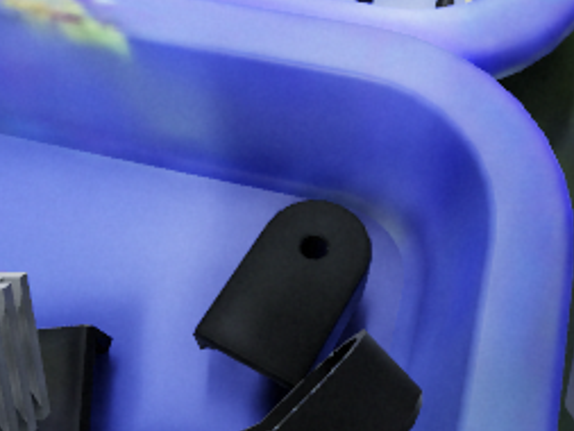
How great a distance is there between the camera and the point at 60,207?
0.16 metres

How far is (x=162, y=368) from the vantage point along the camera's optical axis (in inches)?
5.41

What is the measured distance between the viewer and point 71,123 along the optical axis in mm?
169

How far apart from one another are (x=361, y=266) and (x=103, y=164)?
83 mm

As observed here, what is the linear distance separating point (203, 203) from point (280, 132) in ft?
0.10

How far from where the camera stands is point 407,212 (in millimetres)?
147

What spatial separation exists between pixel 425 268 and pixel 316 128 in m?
0.04

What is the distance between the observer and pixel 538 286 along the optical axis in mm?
104

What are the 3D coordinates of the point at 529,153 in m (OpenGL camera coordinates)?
(0.050, 0.012, -0.119)

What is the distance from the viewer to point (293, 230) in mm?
134

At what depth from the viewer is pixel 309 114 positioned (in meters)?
0.14

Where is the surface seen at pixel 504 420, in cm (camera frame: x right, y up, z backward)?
(3.8, -3.5, -9.3)

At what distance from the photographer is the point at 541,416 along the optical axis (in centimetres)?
9.3

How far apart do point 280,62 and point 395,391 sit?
0.08 metres

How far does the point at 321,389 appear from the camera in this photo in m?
0.08

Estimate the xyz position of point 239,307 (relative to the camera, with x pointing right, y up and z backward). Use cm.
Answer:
(-1.0, -2.0, -12.4)
